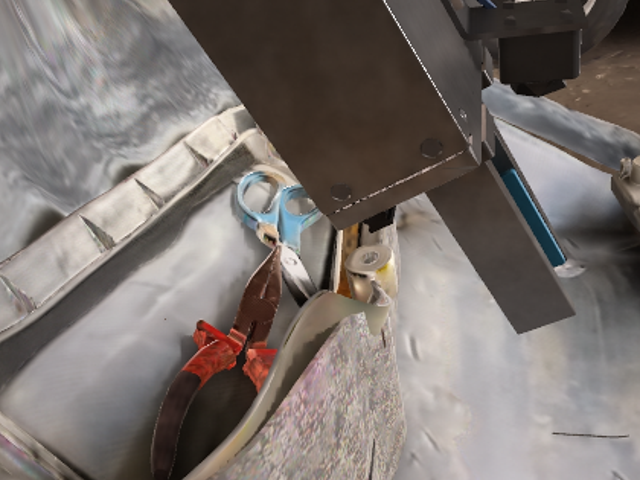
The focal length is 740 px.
Could you check which is nearer to the camera, the pliers at (165,436) or the blue handled scissors at (275,224)?

the pliers

How much distance separates the camera from the surface at (639,147)? I need it in centimeters.

around 66.0 centimetres

Please tell me the depth of the surface at (500,332) as seen from the camera. I need it in centimeters.

around 54.3 centimetres

The surface at (453,185) — depth? I need it in centimeters.

around 24.2 centimetres

I need to know which of the surface at (233,76) and the surface at (442,470) is farther from the camera.

the surface at (442,470)

What distance separates the blue handled scissors at (275,224) from the pliers at (165,436)? I need it in centimeters.

around 21.3 centimetres

How far is it from the surface at (233,76) over to the surface at (453,185)? I need it in centimeters.

around 9.2 centimetres

Checking: how far is the surface at (304,137) from my camera right now? I need it in centimeters.

around 18.5 centimetres

